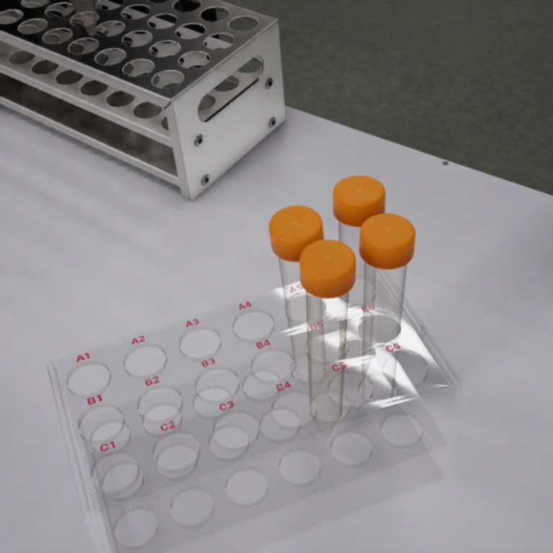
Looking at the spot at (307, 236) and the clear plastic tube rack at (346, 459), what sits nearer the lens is the spot at (307, 236).
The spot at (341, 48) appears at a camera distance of 185.4 centimeters.
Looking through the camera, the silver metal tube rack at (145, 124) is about 51.7 centimeters away.
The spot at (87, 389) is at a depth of 43.9 centimeters.
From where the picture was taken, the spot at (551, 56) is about 178.1 centimeters away.
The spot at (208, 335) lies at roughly 45.8 centimeters from the camera.
